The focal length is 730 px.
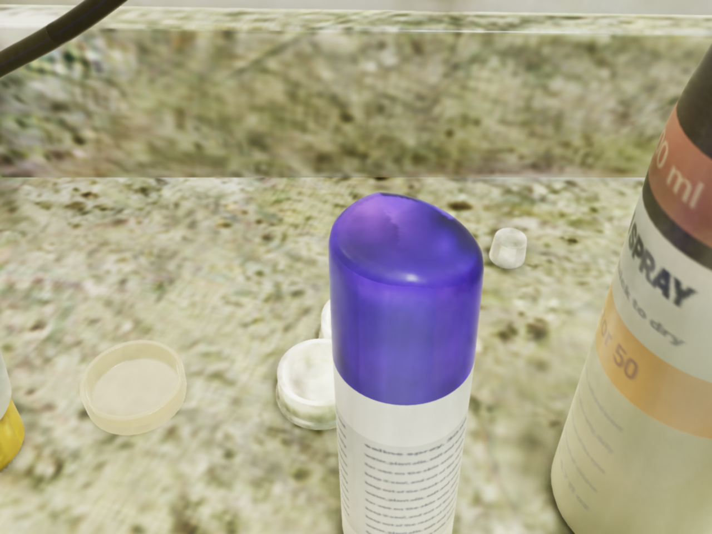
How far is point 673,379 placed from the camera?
16.9cm

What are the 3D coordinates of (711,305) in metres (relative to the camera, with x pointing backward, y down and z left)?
(-0.151, 0.008, -0.074)

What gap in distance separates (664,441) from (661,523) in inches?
1.43

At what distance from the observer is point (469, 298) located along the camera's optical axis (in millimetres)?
153

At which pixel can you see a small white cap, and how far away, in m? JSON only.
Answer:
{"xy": [511, 253], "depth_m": 0.316}

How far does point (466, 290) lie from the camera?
150mm

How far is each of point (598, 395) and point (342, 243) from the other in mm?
90

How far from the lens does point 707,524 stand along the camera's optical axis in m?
0.205

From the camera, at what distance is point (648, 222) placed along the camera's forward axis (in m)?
0.160

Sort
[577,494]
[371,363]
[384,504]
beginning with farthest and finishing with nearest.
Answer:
1. [577,494]
2. [384,504]
3. [371,363]

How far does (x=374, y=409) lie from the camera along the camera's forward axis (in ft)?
0.556

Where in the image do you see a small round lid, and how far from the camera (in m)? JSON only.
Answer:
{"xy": [130, 386], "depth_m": 0.269}

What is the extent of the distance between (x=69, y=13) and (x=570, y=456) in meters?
0.214

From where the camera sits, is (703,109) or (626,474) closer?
(703,109)

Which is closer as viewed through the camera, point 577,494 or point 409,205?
point 409,205

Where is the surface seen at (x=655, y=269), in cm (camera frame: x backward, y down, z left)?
(-16.0, 0.1, -6.5)

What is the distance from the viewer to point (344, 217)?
0.158 metres

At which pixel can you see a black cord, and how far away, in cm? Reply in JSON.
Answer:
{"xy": [44, 39], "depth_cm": 24.8}

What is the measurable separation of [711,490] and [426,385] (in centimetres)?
8.8

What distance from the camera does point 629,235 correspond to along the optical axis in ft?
0.565
